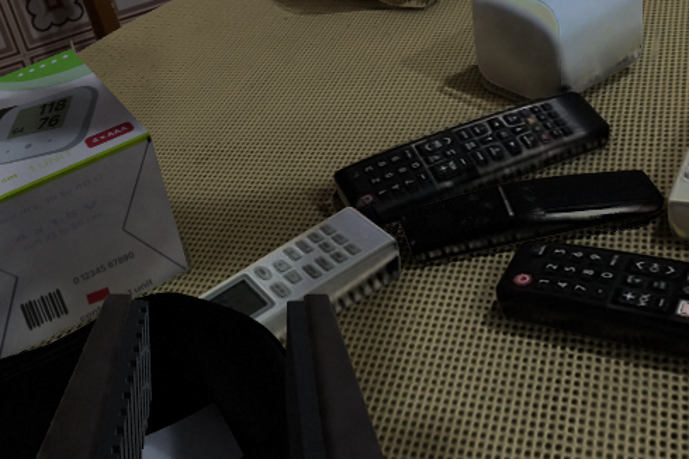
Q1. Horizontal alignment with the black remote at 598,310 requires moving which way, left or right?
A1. Right

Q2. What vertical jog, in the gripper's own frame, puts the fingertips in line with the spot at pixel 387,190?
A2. Down by 11.0 centimeters

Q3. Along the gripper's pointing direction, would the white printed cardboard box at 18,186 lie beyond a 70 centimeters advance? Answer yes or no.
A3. No

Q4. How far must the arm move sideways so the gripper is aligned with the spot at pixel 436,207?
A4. Right by 11.5 centimeters

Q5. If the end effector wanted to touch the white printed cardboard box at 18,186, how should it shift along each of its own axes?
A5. Left by 11.4 centimeters, then down by 9.3 centimeters, then forward by 31.2 centimeters

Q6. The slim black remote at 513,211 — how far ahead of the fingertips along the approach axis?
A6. 30.7 centimeters

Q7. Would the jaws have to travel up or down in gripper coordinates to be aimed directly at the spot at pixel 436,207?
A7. Down

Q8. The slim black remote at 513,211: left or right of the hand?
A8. Right

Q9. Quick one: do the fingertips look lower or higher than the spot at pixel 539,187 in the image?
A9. Lower

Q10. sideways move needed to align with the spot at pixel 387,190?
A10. Right by 9.0 centimeters

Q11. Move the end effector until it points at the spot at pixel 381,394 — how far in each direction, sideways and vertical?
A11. Right by 7.1 centimeters, then down by 16.4 centimeters

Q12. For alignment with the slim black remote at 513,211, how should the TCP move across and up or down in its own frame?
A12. Right by 15.1 centimeters, then down by 10.6 centimeters

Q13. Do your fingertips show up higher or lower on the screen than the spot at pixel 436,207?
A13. Lower

